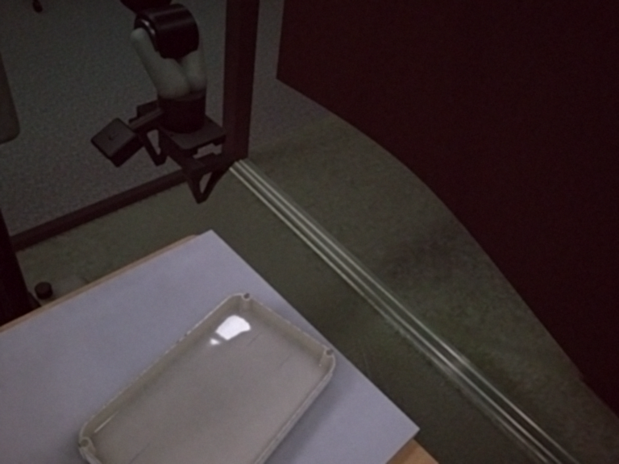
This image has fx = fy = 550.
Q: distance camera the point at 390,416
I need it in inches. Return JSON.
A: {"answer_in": 31.1}
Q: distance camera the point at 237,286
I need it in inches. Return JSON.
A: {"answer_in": 36.4}
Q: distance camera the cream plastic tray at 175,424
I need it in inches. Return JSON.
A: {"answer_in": 28.6}
